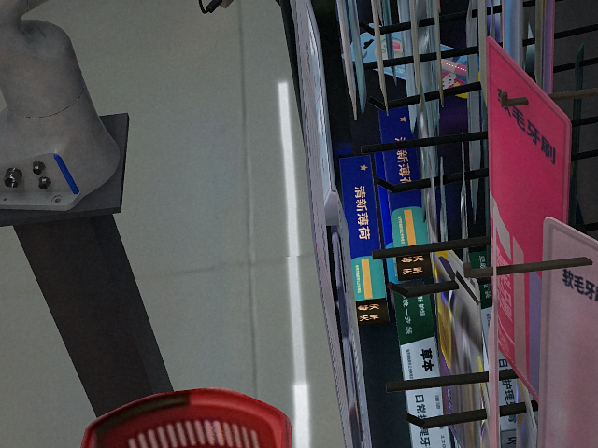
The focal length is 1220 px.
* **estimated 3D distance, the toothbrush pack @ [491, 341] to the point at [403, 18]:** 0.68m
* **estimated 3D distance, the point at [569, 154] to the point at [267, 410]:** 1.37m
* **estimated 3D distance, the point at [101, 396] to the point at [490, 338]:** 1.66m
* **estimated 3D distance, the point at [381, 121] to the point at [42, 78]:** 0.46m
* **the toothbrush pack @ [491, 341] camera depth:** 0.49m
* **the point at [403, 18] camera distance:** 1.13m
